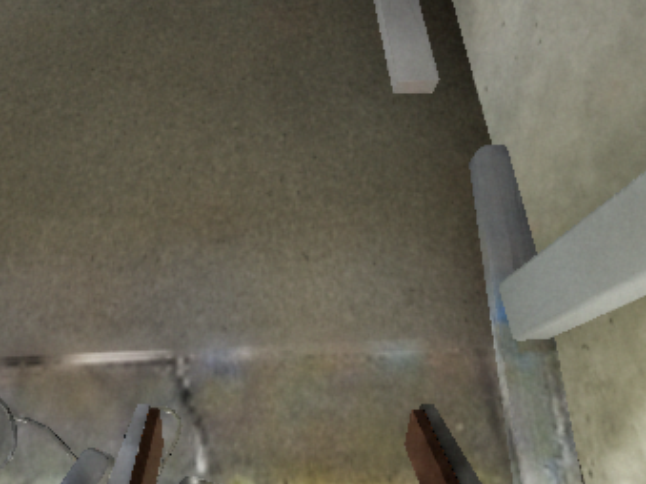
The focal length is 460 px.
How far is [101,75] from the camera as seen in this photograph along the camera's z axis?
79.0 centimetres

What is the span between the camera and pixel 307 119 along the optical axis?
2.642 ft

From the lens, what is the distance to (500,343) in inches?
25.41

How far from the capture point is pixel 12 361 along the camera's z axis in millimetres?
555

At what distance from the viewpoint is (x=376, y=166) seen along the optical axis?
0.78 meters

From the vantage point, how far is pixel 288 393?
0.60 m

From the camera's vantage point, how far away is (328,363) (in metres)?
0.63

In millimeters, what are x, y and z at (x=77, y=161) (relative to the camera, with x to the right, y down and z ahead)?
(-414, -129, 706)

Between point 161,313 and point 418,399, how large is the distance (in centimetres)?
36.6

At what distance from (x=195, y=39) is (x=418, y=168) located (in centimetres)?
47.0

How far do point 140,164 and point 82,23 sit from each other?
34.9 centimetres

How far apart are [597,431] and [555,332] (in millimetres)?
120

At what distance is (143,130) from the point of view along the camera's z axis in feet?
2.46

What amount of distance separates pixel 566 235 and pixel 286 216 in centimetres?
35.9

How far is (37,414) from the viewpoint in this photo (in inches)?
20.92

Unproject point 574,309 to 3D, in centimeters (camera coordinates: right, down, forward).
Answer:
(24.8, 7.6, 53.6)

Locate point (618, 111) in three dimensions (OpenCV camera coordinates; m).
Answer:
(0.300, -0.134, 0.576)
